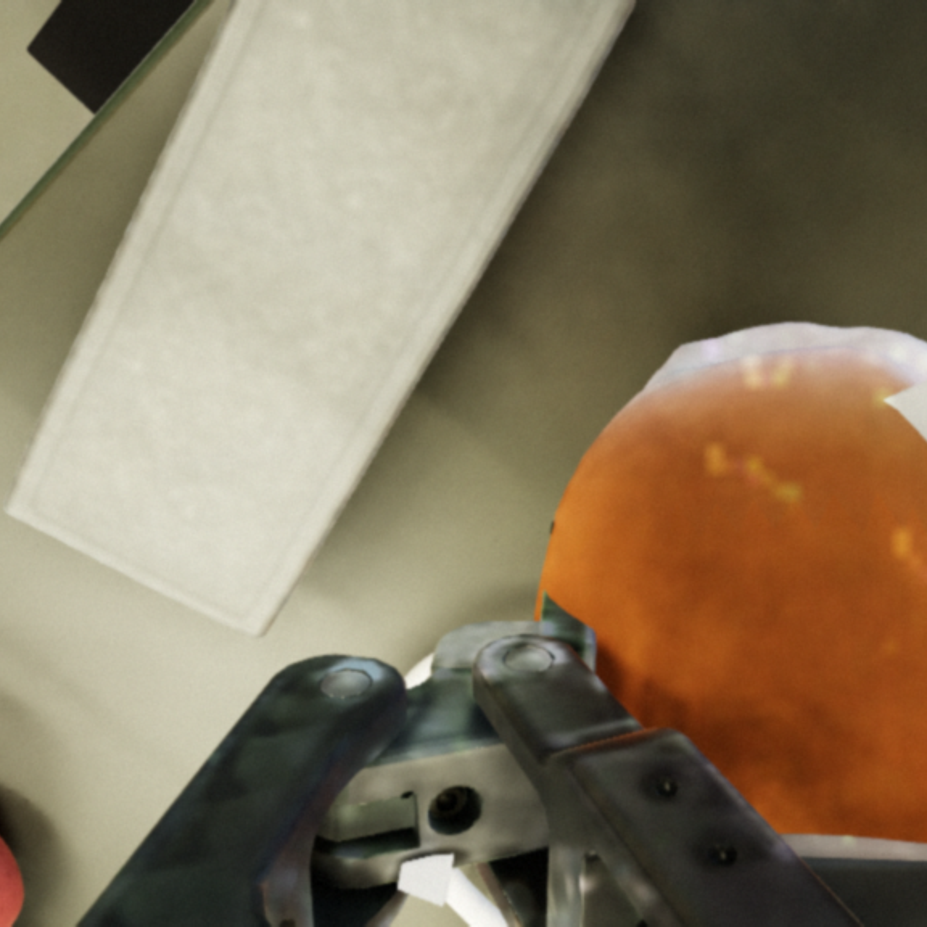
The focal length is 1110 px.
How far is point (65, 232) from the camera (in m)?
0.202
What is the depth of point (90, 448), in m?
0.185
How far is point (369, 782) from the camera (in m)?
0.111
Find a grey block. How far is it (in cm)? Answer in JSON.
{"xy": [148, 457], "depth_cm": 18.6}
